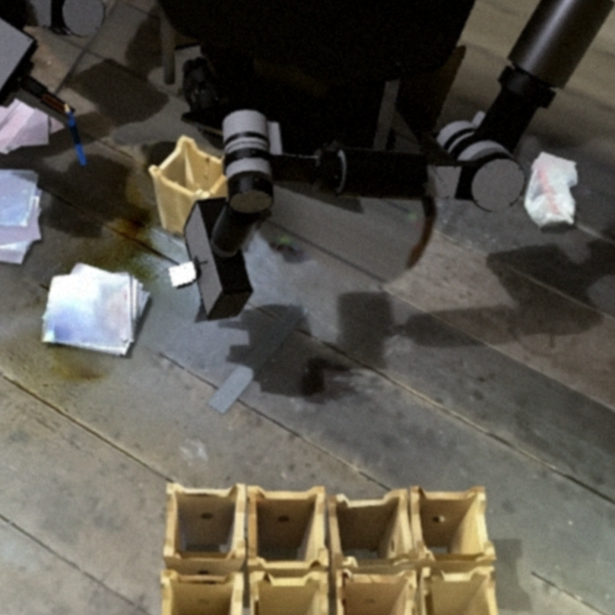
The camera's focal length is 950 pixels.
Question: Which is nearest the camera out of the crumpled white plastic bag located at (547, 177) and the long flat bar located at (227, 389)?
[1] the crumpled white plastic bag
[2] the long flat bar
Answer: [2]

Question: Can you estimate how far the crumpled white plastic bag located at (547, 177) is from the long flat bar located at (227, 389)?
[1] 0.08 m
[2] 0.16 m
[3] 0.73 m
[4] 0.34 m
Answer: [3]

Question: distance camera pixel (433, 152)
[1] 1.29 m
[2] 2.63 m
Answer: [1]

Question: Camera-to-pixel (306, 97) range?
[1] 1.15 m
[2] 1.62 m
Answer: [2]

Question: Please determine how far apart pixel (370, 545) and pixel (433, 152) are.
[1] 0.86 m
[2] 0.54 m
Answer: [2]

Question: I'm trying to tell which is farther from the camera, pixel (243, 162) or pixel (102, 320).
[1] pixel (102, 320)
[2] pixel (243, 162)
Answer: [1]

